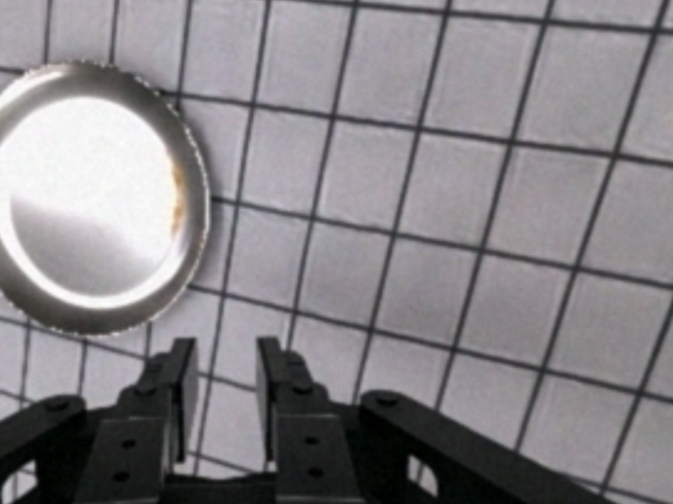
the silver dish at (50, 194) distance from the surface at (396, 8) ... 0.194 m
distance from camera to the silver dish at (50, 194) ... 0.235 m
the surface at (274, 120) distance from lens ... 0.226 m
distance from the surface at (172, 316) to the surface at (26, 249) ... 0.093 m
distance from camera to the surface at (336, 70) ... 0.222 m
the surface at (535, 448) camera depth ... 0.247 m
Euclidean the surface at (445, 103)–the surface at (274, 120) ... 0.075 m
